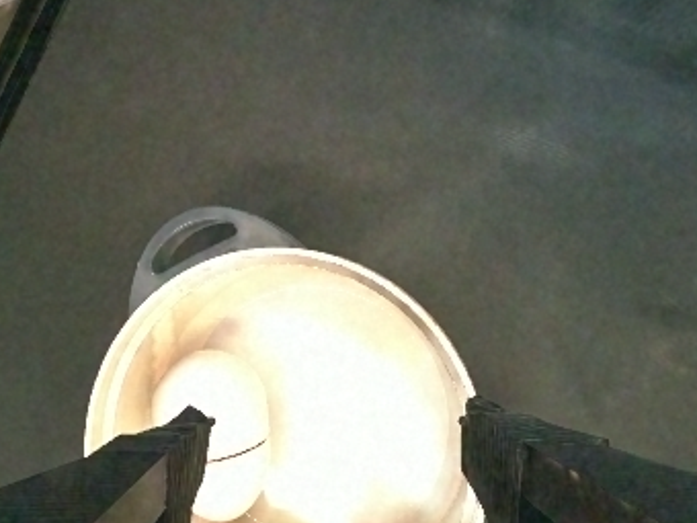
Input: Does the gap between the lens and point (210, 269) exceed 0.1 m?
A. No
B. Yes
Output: B.
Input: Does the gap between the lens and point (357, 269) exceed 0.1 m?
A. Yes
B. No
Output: A.
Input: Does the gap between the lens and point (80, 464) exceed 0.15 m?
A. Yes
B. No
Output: B.
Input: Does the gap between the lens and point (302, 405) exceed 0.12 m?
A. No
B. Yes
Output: B.
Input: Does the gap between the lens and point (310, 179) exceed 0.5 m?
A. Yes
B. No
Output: B.
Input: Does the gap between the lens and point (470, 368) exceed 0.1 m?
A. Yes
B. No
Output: A.
